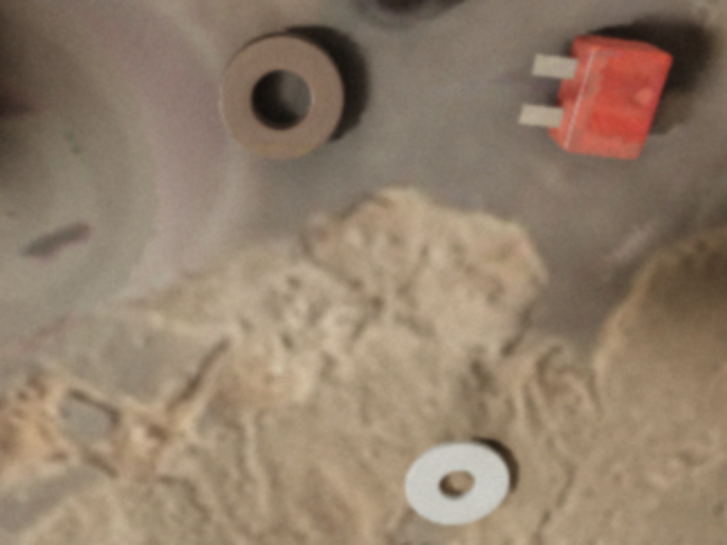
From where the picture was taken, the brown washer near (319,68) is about 16.2 cm away.
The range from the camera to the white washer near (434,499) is 21.4 cm.
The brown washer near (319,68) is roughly 2.4 cm across.
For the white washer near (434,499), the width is 2.5 cm.
